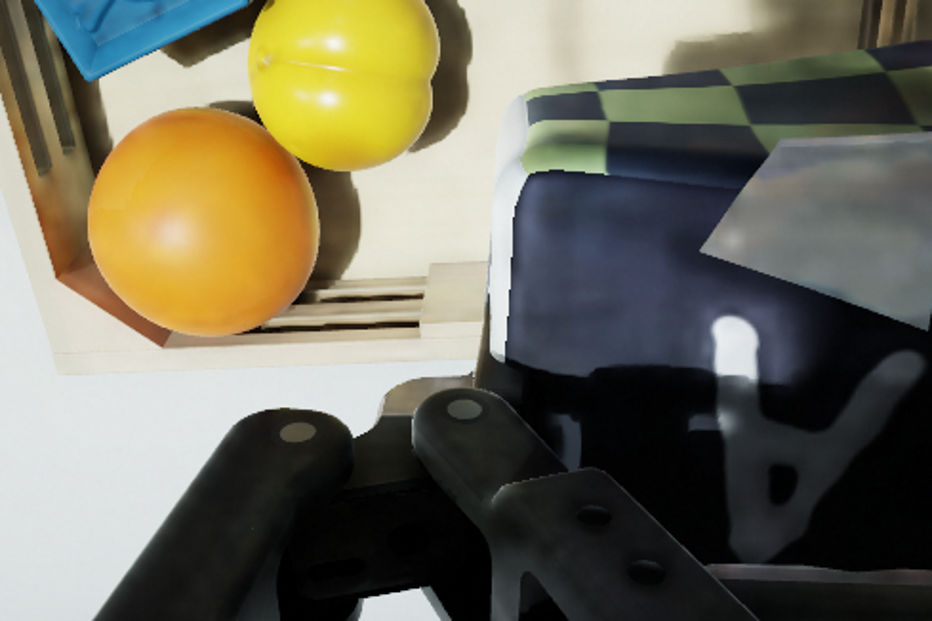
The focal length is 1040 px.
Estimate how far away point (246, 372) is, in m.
0.413
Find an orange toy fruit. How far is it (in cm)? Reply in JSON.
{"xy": [220, 252], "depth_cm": 31.0}
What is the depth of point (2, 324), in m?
0.402
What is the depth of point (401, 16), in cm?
29.5
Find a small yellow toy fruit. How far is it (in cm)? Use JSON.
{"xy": [359, 94], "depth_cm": 29.5}
